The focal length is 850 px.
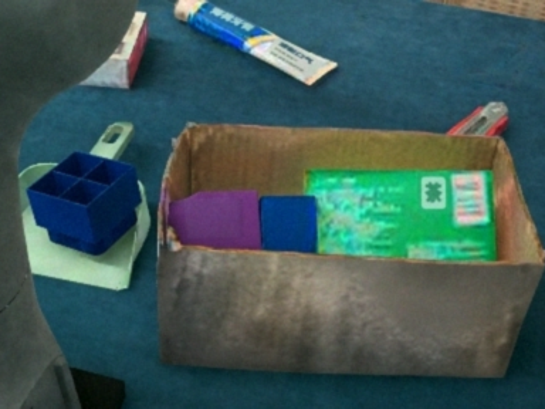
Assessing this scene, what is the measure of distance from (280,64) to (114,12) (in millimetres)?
628

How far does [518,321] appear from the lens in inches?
23.58

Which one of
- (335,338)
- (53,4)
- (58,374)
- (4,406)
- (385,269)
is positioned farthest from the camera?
(335,338)

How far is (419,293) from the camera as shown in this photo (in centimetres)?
58.0

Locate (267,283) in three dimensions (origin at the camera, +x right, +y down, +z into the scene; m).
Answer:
(-0.003, 0.053, 0.571)

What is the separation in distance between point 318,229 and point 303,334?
0.250 feet

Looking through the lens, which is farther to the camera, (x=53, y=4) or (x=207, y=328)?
(x=207, y=328)

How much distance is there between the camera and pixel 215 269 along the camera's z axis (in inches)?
22.21

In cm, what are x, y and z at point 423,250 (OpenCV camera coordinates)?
(10.8, 3.3, 61.1)

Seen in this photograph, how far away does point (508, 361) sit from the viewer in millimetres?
625

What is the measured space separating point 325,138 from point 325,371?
180 millimetres

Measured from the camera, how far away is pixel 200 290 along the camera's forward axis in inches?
22.71

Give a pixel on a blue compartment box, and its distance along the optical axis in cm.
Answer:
(91, 193), 69.9 cm

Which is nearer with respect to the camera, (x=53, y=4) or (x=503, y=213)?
(x=53, y=4)

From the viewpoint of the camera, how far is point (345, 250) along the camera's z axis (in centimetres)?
61.3

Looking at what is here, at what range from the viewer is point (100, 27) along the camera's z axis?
0.326 meters

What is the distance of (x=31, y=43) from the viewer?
0.312 m

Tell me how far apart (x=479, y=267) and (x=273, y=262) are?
0.135 metres

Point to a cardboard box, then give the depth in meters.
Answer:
(409, 317), 0.594 meters
